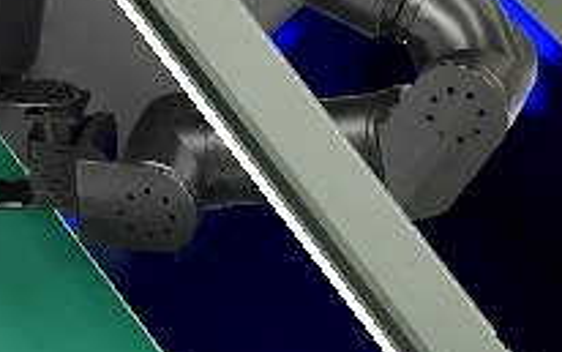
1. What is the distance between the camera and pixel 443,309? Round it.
approximately 2.3 metres
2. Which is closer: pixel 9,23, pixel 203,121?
pixel 203,121
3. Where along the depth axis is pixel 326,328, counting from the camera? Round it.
approximately 3.8 metres
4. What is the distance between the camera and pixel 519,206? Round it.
approximately 3.8 metres
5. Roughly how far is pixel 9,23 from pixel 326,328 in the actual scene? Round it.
approximately 0.4 metres
